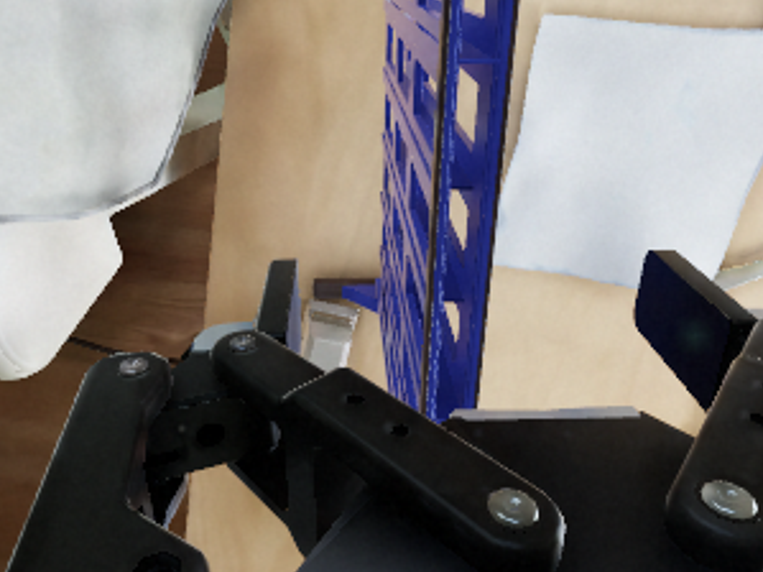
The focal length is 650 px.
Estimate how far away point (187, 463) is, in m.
0.12
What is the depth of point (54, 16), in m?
0.25
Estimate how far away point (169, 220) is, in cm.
122.0
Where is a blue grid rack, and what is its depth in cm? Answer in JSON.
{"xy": [419, 246], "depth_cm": 20.5}
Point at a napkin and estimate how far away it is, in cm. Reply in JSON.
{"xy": [588, 151], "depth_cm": 40.7}
